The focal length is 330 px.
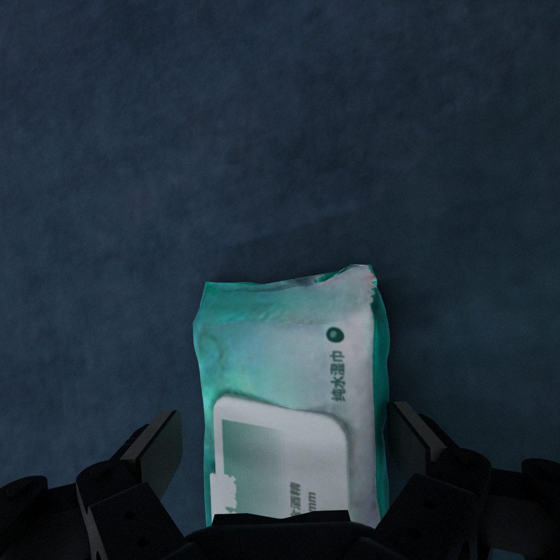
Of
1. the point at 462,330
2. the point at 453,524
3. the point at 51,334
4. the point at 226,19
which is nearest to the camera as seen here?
the point at 453,524

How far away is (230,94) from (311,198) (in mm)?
79

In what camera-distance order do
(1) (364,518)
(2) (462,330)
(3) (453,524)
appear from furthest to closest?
(2) (462,330), (1) (364,518), (3) (453,524)

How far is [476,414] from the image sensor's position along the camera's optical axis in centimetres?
16.0

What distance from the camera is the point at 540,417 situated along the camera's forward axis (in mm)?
152

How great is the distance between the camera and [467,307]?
15.9 cm

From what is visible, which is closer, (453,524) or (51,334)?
(453,524)

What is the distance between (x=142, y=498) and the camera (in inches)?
2.85

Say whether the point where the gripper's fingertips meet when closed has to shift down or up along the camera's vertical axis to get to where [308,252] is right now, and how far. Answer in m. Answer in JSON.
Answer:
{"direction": "up", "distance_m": 0.077}

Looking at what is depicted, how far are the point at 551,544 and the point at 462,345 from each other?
91mm

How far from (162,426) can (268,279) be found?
0.094 meters

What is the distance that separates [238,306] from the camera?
0.158 meters

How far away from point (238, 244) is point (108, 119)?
125 millimetres

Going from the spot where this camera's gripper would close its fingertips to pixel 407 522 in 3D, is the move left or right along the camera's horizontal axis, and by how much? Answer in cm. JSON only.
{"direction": "right", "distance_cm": 2.3}

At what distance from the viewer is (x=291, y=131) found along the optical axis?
181 millimetres

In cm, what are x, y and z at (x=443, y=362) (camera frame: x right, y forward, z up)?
(8.2, 16.3, -4.1)

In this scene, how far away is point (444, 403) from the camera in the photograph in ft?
0.537

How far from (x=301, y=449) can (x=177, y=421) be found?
51 mm

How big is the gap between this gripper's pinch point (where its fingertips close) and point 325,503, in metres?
0.033

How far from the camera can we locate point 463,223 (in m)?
0.159

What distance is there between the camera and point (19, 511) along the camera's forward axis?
7.7cm

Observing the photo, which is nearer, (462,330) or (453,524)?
(453,524)

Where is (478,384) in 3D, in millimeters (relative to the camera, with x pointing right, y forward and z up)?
(97, 159, -51)

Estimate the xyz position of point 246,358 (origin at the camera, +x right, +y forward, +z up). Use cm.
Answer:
(-1.5, 14.5, -3.5)

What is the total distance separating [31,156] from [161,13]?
0.134 meters

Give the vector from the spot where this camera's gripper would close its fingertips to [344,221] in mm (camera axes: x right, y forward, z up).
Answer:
(33, 33, 92)

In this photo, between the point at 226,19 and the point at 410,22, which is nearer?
the point at 410,22
